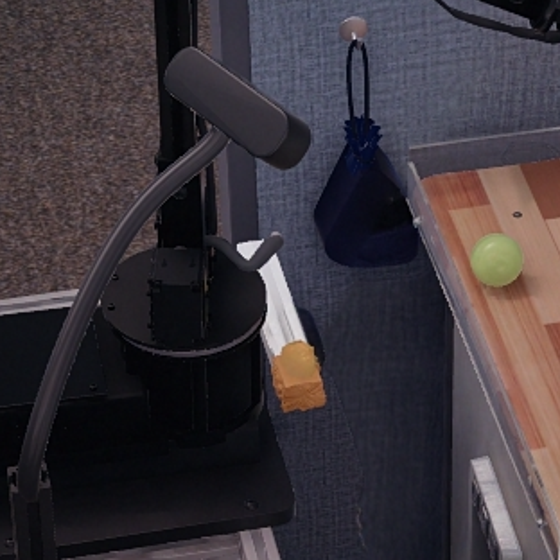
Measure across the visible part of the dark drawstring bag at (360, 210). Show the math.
Real size ≈ 8.4 cm
Edges: (341, 152), (379, 267)
Size in pixels = √((379 − 341)² + (267 − 152)²) = 121 px
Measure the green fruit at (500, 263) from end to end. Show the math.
Real size ≈ 3.4 cm
Edges: (477, 240), (514, 277)
Size in pixels = √((514 − 477)² + (277 − 240)²) = 52 px
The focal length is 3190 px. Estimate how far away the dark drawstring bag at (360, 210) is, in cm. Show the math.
Depth = focal length × real size ÷ size in pixels = 3190 × 8.4 ÷ 121 = 221.5 cm
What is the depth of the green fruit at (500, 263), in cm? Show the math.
Depth = focal length × real size ÷ size in pixels = 3190 × 3.4 ÷ 52 = 208.6 cm
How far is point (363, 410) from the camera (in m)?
2.325
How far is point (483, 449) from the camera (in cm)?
213.4
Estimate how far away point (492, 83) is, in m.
2.196
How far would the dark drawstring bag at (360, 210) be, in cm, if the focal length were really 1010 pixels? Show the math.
Depth = focal length × real size ÷ size in pixels = 1010 × 8.4 ÷ 121 = 70.1 cm
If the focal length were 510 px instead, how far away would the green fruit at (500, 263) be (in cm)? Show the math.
Depth = focal length × real size ÷ size in pixels = 510 × 3.4 ÷ 52 = 33.3 cm
